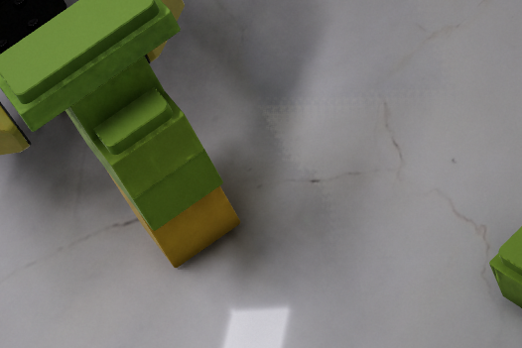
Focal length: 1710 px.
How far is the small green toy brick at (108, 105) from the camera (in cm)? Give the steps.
Physical span ~ 3.2 cm
Endpoints: (80, 125), (154, 73)
Apparent span = sqrt((154 - 80)**2 + (125 - 73)**2) = 90 px
Depth = focal length * physical span / apparent span = 1710 * 3.2 / 90 = 60.8 cm
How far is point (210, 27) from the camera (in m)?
0.750
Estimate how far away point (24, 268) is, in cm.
70.1
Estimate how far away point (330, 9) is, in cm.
72.8
